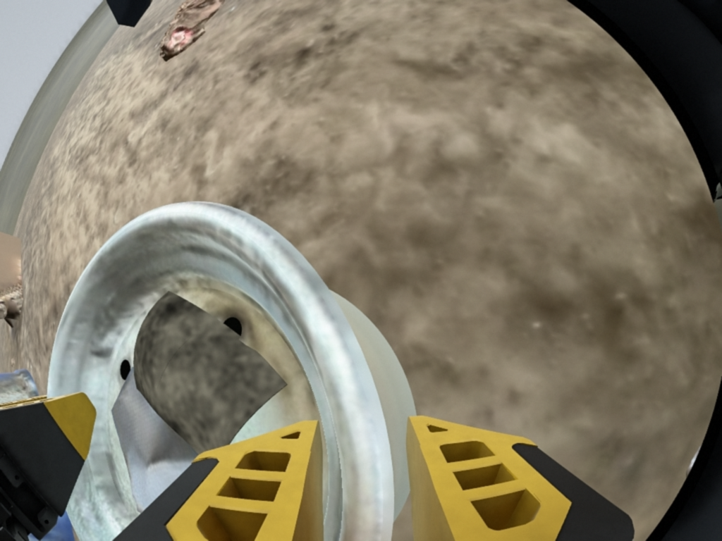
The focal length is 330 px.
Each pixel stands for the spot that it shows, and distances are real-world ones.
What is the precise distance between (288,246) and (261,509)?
0.239ft

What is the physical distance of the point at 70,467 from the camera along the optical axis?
96 millimetres

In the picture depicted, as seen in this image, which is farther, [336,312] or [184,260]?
[184,260]

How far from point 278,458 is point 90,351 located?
0.15 m

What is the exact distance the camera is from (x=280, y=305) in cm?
10.7

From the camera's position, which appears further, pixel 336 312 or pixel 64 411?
pixel 64 411

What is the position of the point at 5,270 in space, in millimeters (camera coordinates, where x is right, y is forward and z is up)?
(-882, 485, -1)

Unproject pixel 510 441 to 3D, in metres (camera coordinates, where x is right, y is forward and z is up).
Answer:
(0.034, 0.063, -0.039)

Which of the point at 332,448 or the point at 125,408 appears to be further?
the point at 125,408

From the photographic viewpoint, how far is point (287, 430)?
7.8 centimetres

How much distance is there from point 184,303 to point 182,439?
6.2 centimetres

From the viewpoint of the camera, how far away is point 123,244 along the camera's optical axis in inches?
5.14

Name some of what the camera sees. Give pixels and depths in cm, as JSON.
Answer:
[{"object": "dark grey sandpaper sheet", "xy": [178, 349], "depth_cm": 12.0}, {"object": "brown rag", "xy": [192, 11], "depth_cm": 40.7}]

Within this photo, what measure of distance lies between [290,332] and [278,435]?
0.04 metres

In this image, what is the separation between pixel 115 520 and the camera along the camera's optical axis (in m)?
0.11

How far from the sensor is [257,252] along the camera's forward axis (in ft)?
0.33

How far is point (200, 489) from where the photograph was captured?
0.153 feet

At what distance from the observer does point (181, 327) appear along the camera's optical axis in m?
0.13
